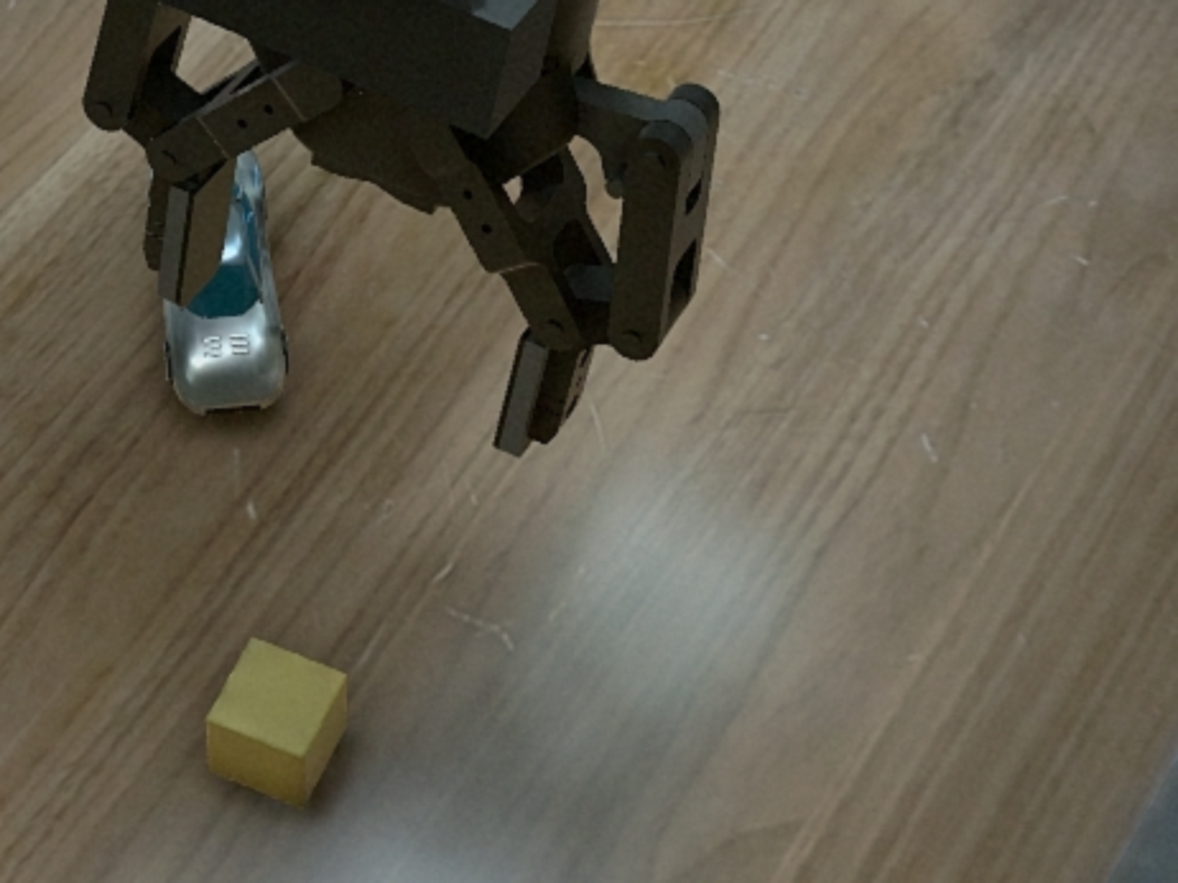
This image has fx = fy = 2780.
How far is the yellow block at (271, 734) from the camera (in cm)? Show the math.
Actual size ~ 3.5 cm
Edge pixels: (250, 786), (303, 657)
Apparent size = sqrt((303 - 250)**2 + (786 - 657)**2) = 139 px
Distance = focal length * actual size / apparent size = 2780 * 3.5 / 139 = 70.0 cm
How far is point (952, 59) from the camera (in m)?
0.830
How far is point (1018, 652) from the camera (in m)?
0.710
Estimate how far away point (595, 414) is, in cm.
75.2
